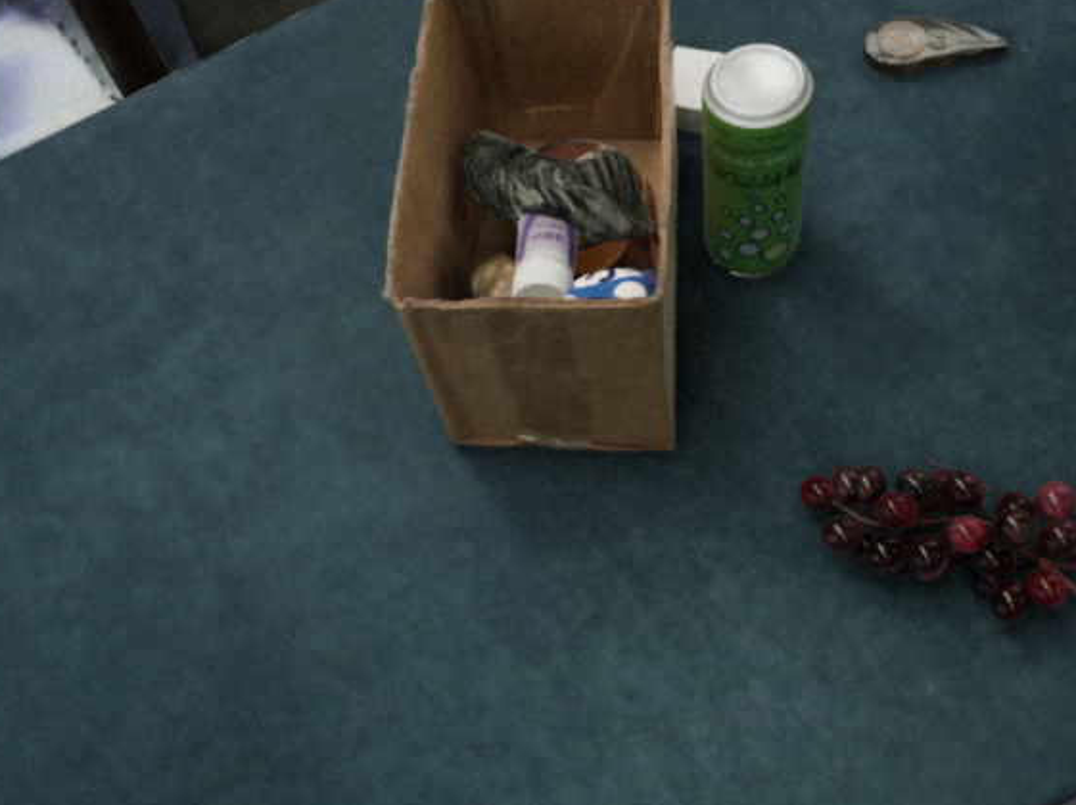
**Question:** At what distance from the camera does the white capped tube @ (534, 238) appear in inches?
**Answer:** 27.5 in

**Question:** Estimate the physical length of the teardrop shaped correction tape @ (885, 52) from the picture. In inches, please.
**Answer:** 3.6 in

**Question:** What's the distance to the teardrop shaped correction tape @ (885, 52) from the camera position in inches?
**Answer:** 32.6 in

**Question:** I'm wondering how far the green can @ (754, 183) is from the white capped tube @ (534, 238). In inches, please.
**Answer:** 4.8 in

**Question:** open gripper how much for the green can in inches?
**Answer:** 2.2 in

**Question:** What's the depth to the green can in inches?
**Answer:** 27.2 in

